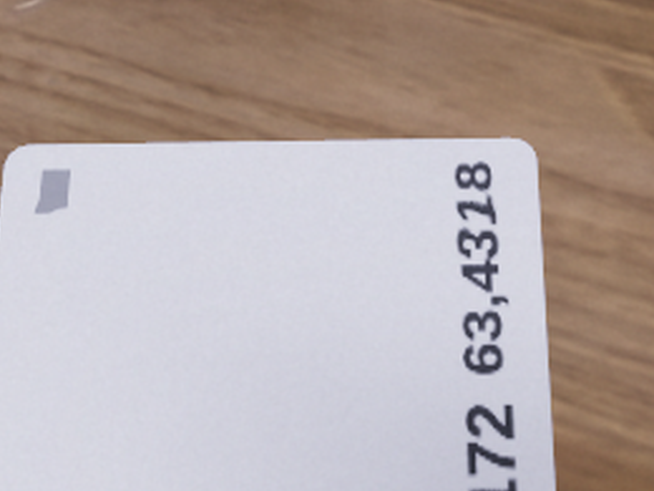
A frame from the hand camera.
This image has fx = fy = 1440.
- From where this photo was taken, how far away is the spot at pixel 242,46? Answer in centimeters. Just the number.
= 31.0
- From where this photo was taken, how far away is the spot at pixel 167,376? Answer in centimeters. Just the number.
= 13.7
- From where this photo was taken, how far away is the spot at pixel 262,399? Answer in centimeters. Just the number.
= 13.5
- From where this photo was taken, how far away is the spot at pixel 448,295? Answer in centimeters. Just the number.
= 14.0
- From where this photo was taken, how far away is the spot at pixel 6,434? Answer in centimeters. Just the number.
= 13.4
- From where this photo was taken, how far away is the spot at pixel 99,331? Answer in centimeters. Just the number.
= 13.9
